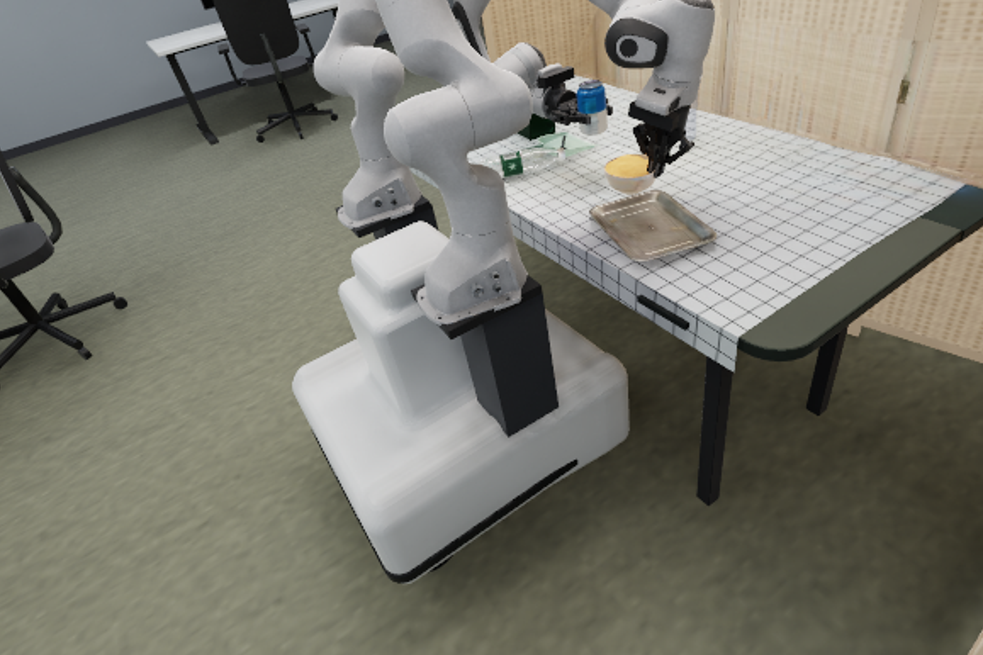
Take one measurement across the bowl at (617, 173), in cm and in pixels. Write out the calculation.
Real span: about 10.1 cm
Edge pixels: (604, 174), (653, 174)
Span in the image = 653 - 604 = 49 px
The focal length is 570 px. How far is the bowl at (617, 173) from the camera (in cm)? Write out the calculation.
Depth = focal length * real span / span in the image = 570 * 10.1 / 49 = 117.5 cm
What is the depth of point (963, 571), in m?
1.253
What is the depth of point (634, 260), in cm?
111.7
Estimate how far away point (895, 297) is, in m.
1.697
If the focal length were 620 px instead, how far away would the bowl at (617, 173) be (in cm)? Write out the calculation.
Depth = focal length * real span / span in the image = 620 * 10.1 / 49 = 127.8 cm
